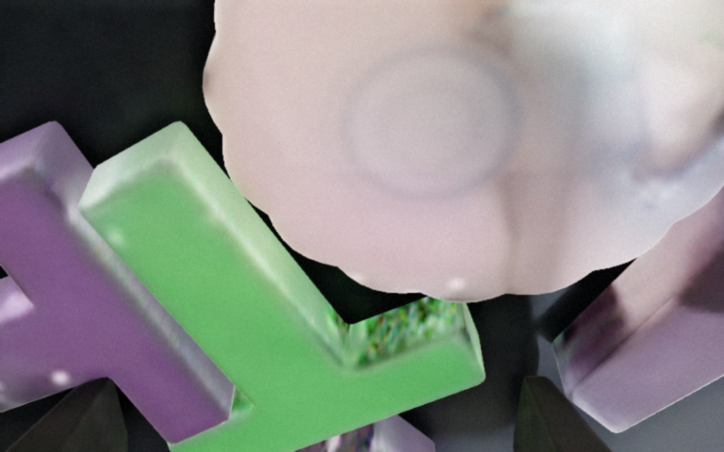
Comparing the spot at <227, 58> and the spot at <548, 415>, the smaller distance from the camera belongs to the spot at <227, 58>.
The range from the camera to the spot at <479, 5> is 2.9 inches.
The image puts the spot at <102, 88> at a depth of 3.4 inches.
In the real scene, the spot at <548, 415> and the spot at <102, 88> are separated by 2.4 inches, point to point.
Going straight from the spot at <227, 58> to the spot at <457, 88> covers 0.8 inches.
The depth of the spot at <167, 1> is 3.2 inches.
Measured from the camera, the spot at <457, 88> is 3.1 inches away.
